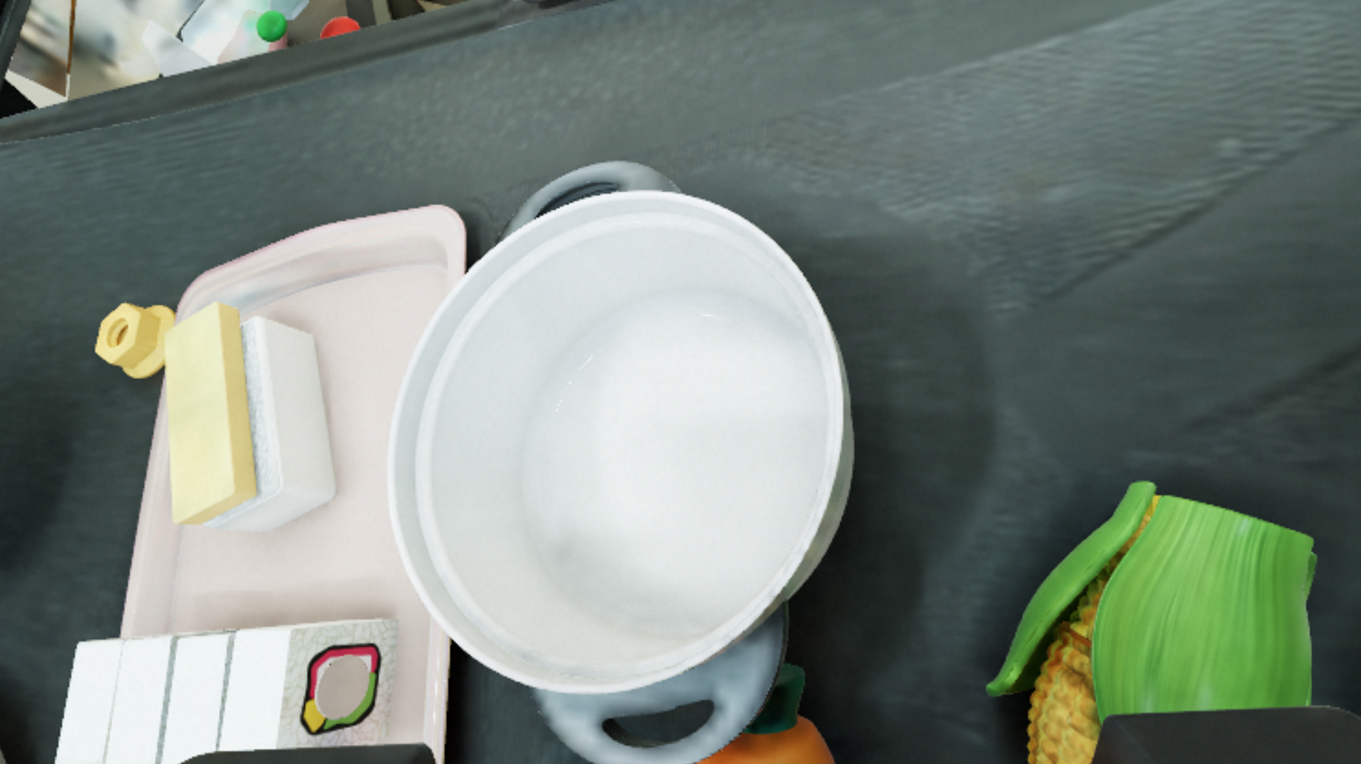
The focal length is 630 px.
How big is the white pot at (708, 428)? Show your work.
Real size ≈ 11.8 cm
Edges: (508, 676), (754, 225)
Size in the image = √((754 − 508)² + (676 − 225)²) = 514 px
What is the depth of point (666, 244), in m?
0.17
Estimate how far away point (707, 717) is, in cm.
17.5
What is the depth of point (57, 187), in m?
0.34
